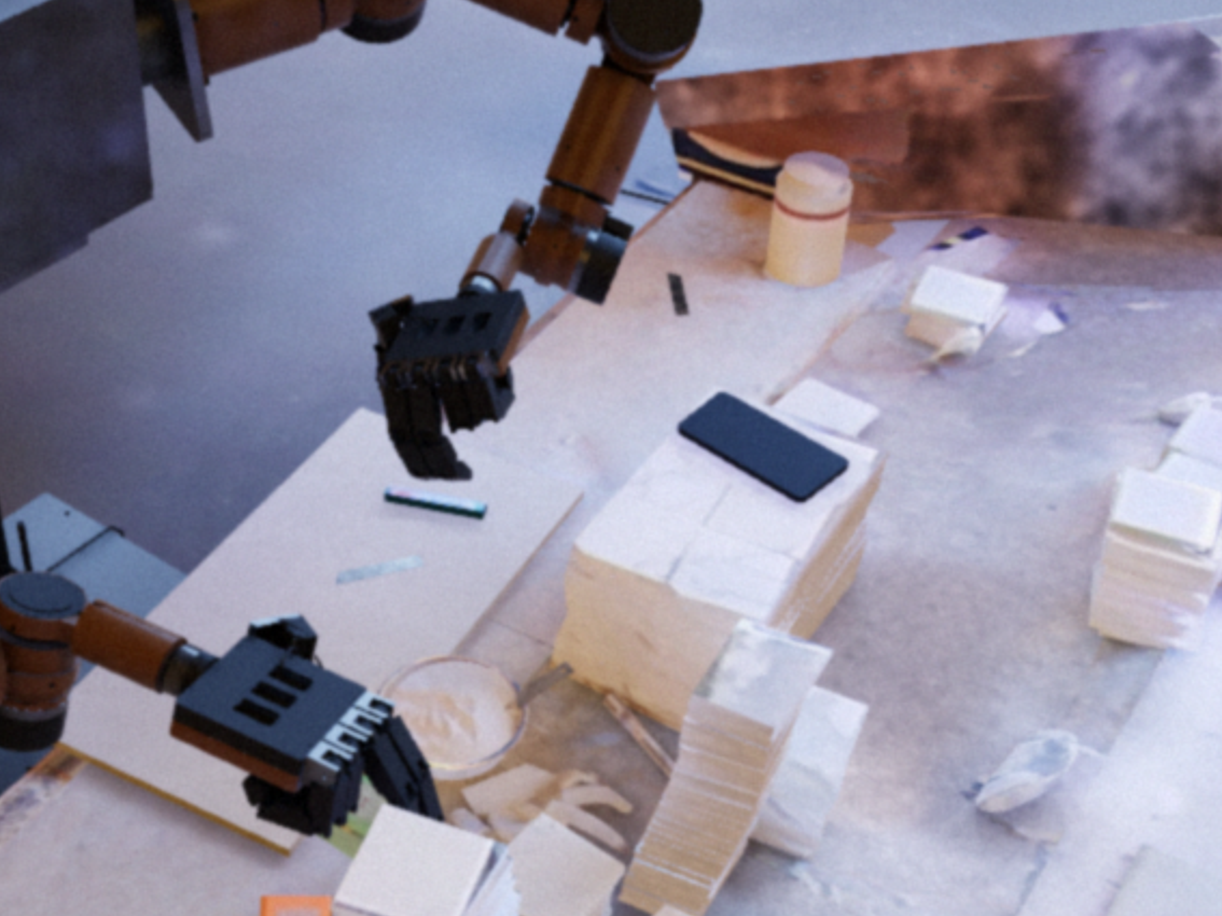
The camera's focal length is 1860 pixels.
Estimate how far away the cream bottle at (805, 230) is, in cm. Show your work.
Physical size ≈ 9.6 cm
Edge pixels: (771, 225), (844, 236)
Size in the image = √((844 - 771)² + (236 - 225)²) = 74 px
Distance = focal length · physical size / size in the image = 1860 · 9.6 / 74 = 241.3 cm
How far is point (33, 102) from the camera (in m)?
1.82
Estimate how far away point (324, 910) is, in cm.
164.9
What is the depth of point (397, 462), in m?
2.16
